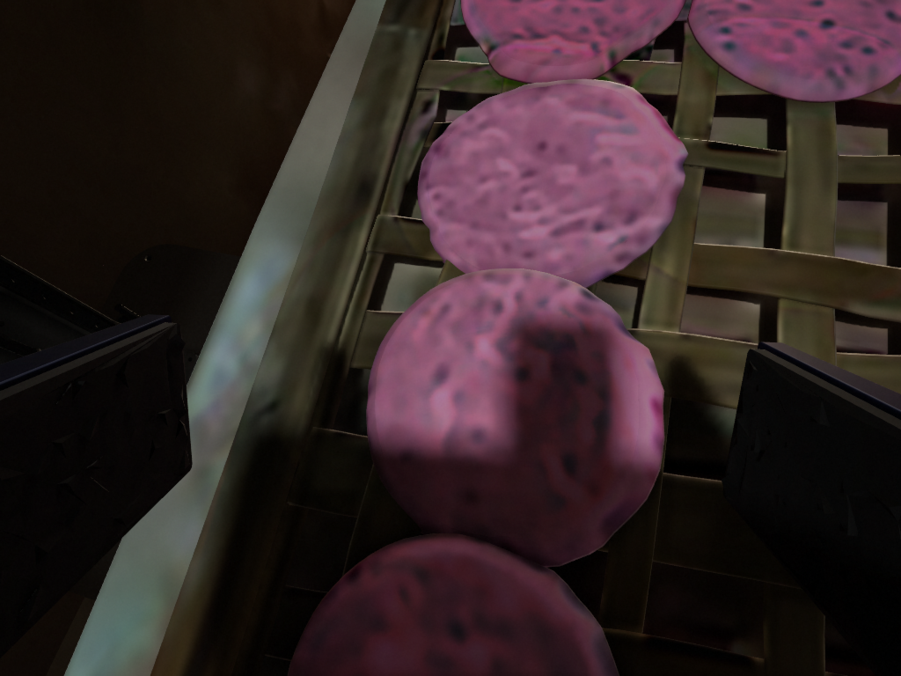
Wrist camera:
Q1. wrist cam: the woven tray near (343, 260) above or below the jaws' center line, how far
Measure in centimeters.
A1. up by 1.4

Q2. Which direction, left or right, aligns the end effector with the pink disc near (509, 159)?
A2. right

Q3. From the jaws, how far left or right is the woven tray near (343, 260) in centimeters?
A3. left by 3.7

